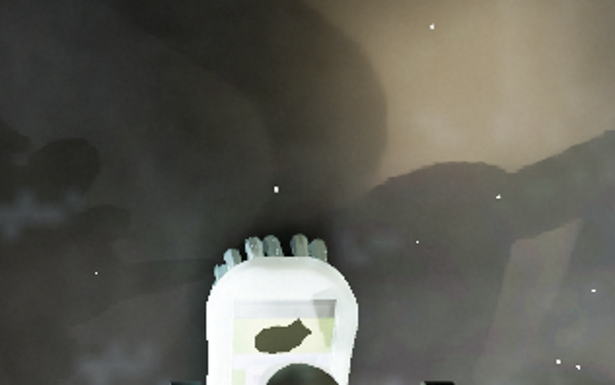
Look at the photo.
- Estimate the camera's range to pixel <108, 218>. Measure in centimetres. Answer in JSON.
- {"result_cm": 18.8}
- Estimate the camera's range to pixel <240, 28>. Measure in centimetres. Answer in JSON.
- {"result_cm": 17.9}
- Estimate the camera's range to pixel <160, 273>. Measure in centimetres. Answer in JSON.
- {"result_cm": 19.6}
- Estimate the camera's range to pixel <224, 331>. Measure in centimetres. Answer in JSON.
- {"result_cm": 17.3}
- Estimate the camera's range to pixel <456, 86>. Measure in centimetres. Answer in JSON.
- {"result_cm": 19.4}
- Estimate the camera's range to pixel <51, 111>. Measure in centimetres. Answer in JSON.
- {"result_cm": 17.6}
